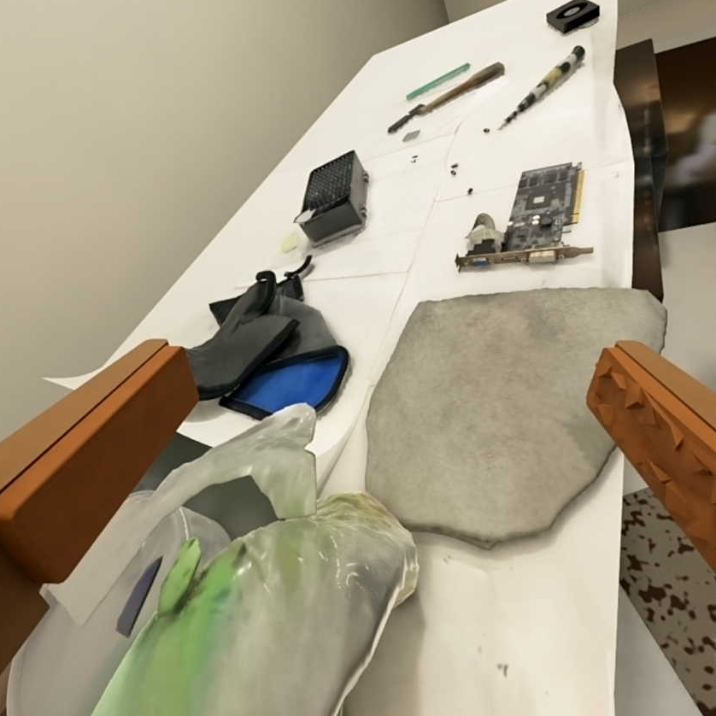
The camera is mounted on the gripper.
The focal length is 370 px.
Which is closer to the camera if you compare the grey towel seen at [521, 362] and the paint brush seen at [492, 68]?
That would be the grey towel.
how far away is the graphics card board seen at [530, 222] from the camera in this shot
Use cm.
I'd say 38.4 centimeters.
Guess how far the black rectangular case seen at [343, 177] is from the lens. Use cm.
Maybe 56.1 centimeters.
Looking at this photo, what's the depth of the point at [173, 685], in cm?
Close to 19.2 centimeters.
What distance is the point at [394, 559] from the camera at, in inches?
7.5 inches.
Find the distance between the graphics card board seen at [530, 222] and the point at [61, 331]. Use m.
That's roughly 0.847 meters.
